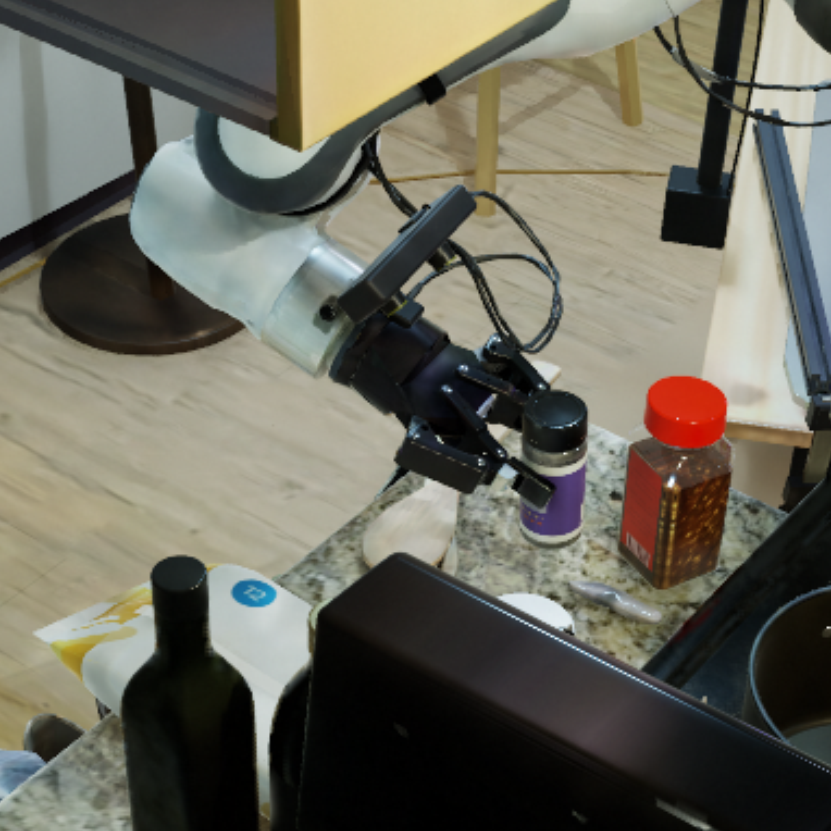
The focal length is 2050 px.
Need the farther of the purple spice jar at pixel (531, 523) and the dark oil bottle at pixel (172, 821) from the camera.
The purple spice jar.

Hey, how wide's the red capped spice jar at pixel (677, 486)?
7 centimeters.

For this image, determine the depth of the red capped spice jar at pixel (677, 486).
139 centimeters.

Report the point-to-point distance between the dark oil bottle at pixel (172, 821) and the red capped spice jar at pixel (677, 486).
45 centimeters.

